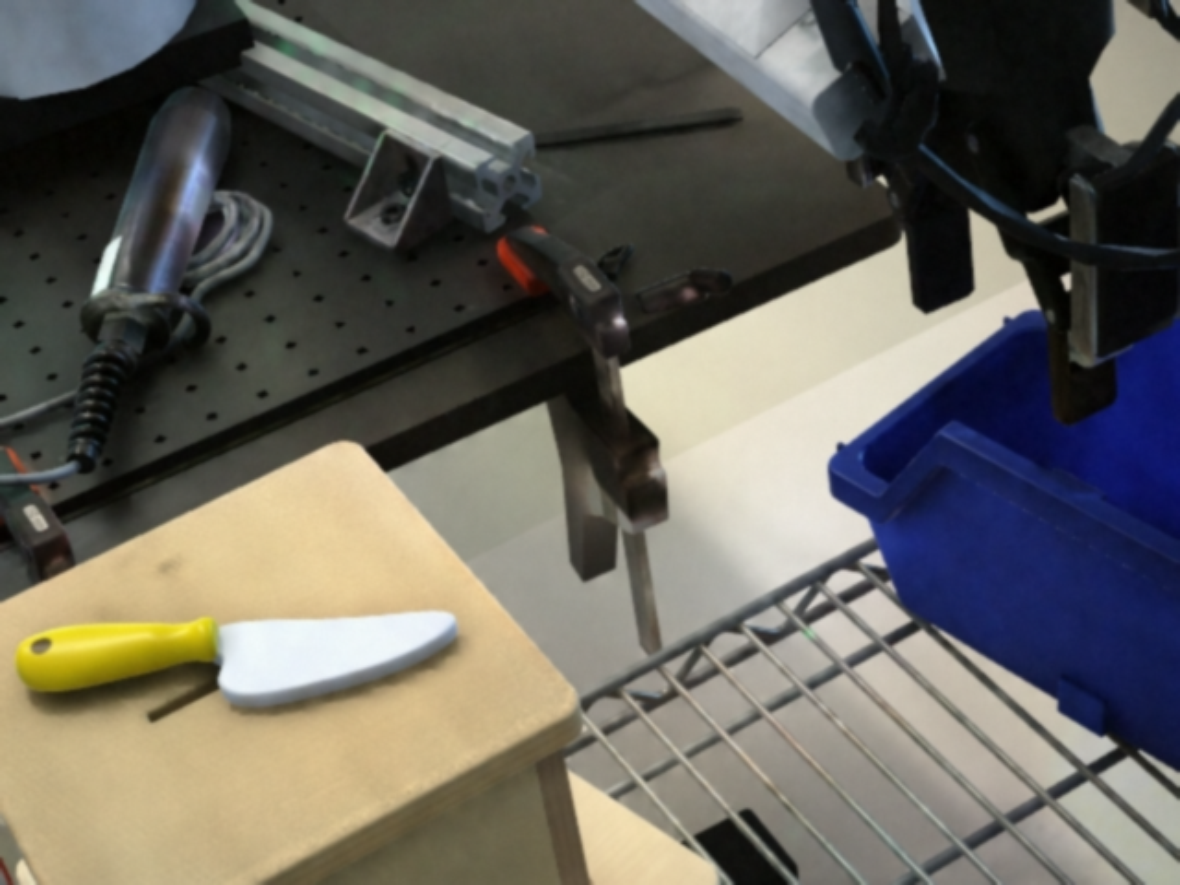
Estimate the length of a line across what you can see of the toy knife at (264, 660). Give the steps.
Real size ≈ 11.8 cm
Edge pixels: (15, 667), (427, 656)
Size in pixels = √((427 − 15)² + (667 − 656)²) = 412 px
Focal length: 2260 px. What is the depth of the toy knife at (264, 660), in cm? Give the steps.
Distance from the camera = focal length × real size / size in pixels = 2260 × 11.8 / 412 = 64.7 cm
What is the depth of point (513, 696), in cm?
62.5
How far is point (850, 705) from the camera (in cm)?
186.4
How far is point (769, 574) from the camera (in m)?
1.992
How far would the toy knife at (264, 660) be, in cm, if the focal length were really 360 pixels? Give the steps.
Distance from the camera = focal length × real size / size in pixels = 360 × 11.8 / 412 = 10.3 cm
